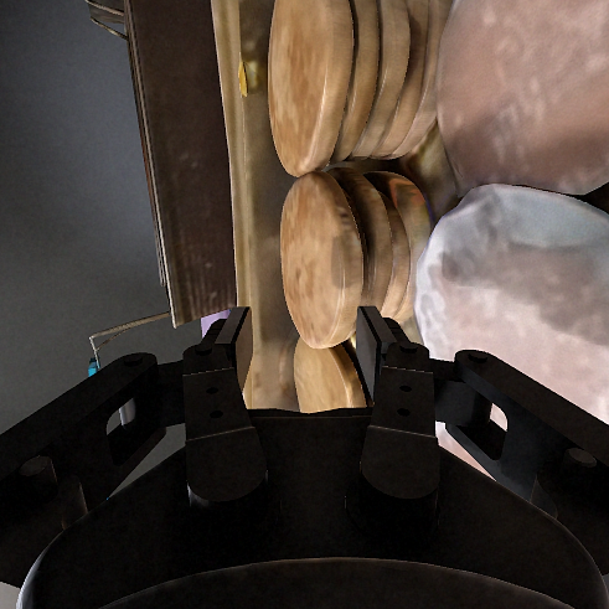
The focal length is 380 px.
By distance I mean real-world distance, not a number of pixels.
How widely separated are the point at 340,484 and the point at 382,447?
0.011 metres

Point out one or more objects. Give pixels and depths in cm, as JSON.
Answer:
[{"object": "patty", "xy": [324, 223], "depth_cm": 19.2}]

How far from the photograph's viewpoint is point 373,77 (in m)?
0.174

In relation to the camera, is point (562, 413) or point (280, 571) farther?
point (562, 413)

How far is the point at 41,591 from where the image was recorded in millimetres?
51

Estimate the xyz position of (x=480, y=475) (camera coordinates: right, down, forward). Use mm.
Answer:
(32, 31, 69)

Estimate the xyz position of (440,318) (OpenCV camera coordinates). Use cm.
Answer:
(7.2, 0.7, 20.1)

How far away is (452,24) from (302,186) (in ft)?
0.327

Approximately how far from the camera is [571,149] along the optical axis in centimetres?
13.1

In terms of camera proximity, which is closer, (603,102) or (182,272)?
(603,102)

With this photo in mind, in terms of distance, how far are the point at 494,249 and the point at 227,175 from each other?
0.277 meters

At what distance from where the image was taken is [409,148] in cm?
21.5

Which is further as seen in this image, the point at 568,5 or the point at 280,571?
the point at 568,5

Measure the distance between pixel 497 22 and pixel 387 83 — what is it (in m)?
0.047

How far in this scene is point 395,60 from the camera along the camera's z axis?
0.170 meters

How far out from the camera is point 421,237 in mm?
211

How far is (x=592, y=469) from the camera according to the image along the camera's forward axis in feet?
0.230

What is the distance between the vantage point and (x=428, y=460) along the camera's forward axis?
61mm
